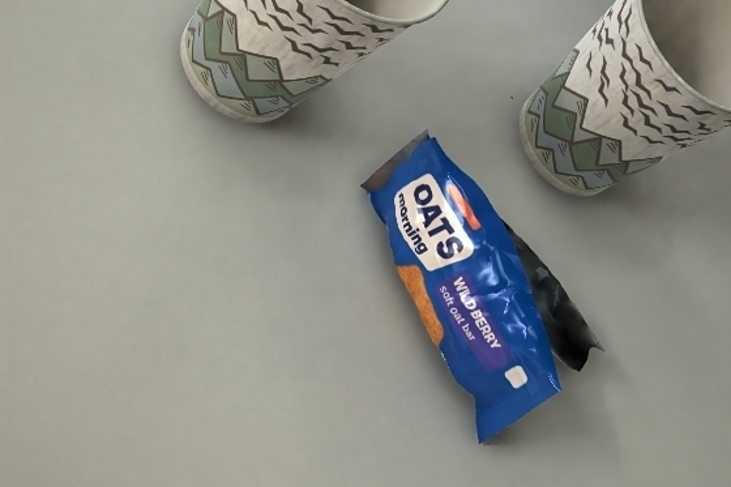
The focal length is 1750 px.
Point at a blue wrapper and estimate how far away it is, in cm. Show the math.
Position in the image: (464, 256)
Endpoints: (387, 160), (544, 400)
Apparent size = sqrt((544 - 387)^2 + (400 - 160)^2) = 287 px
True size ≈ 12.8 cm
Depth = focal length * true size / apparent size = 1750 * 12.8 / 287 = 78.0 cm
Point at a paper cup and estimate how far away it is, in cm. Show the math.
Position in the image: (625, 84)
Endpoints: (589, 30), (711, 135)
Apparent size = sqrt((711 - 589)^2 + (135 - 30)^2) = 161 px
True size ≈ 7.5 cm
Depth = focal length * true size / apparent size = 1750 * 7.5 / 161 = 81.5 cm
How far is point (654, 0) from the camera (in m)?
0.833
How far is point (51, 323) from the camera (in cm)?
67.9
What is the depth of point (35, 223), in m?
0.695
